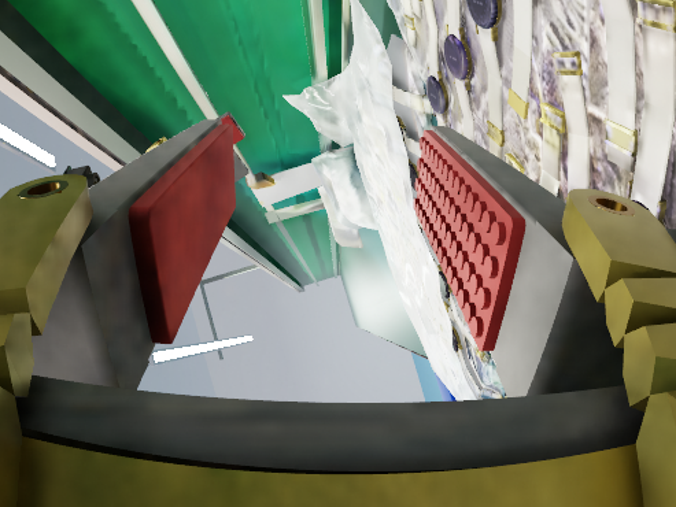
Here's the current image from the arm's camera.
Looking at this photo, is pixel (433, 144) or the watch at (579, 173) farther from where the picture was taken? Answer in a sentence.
Depth comparison of pixel (433, 144) and the watch at (579, 173): the farther is the watch at (579, 173).
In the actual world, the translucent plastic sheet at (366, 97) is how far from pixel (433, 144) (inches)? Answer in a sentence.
From the translucent plastic sheet at (366, 97) to pixel (433, 144) it is 20.3 inches.
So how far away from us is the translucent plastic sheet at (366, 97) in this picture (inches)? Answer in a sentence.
The distance between the lens and the translucent plastic sheet at (366, 97) is 22.6 inches.
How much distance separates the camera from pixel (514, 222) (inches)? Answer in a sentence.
The distance from the camera to pixel (514, 222) is 2.1 inches.
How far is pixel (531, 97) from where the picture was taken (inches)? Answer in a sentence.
The distance from the camera to pixel (531, 97) is 9.3 inches.
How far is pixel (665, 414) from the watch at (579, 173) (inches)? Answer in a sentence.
Measured in 3D, the distance from pixel (665, 414) to the watch at (579, 173) is 8.8 inches.
